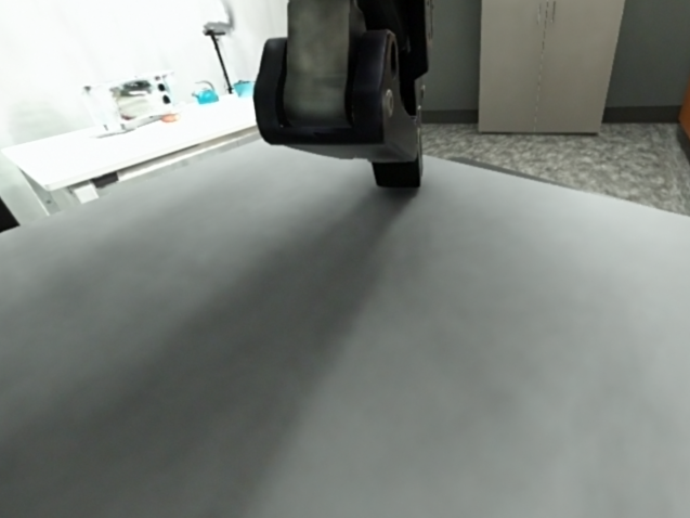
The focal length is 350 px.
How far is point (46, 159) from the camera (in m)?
1.29
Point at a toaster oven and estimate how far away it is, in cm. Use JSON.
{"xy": [111, 99], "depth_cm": 158.6}
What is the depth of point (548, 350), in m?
0.08
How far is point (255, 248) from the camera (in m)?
0.15
